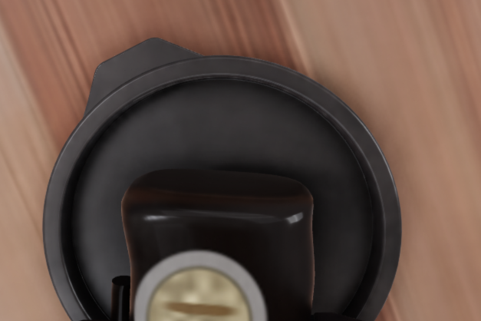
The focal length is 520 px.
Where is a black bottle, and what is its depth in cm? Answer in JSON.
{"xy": [228, 243], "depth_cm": 6.9}
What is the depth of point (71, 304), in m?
0.10
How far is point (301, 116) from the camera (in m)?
0.10
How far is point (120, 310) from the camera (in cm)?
7.9
